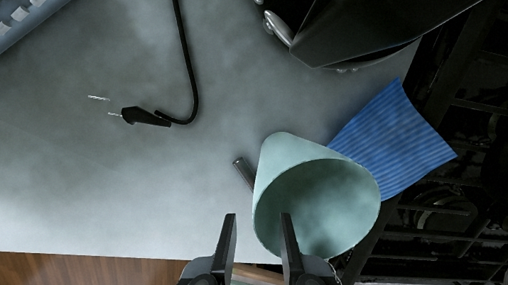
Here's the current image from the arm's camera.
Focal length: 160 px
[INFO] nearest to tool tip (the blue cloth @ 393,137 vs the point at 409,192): The blue cloth @ 393,137.
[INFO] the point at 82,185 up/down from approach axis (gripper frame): Down: 4.0 cm.
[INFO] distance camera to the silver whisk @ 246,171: 21.8 cm.
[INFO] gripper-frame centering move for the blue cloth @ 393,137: Right: 17.4 cm, then up: 2.9 cm.
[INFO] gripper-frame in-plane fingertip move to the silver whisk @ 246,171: Left: 1.5 cm, then down: 1.8 cm.
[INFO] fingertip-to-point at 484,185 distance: 33.3 cm.
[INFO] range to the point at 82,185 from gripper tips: 27.5 cm.
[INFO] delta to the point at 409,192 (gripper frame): Right: 29.6 cm, then down: 10.0 cm, then forward: 18.7 cm.
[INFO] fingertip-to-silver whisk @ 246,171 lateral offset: Left: 1.5 cm.
